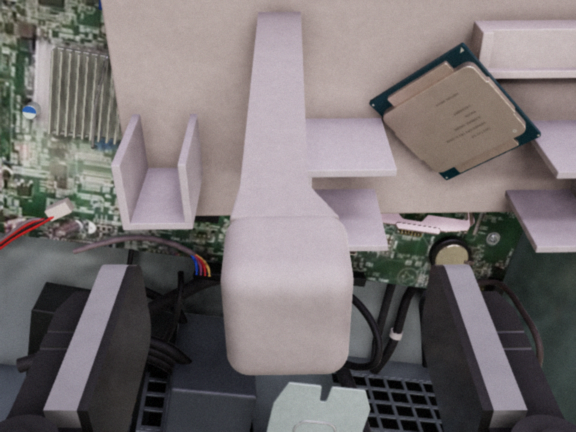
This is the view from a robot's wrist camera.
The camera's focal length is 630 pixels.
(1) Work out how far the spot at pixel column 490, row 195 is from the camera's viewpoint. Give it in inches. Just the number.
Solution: 11.2
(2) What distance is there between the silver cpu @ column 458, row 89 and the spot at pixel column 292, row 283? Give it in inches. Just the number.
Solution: 5.8
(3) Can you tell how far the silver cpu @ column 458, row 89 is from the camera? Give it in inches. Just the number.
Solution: 9.3
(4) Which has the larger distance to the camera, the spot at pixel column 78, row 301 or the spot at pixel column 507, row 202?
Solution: spot at pixel column 507, row 202
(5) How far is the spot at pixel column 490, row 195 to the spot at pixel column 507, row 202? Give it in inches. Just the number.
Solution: 0.4
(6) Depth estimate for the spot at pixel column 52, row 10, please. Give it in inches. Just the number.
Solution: 11.8
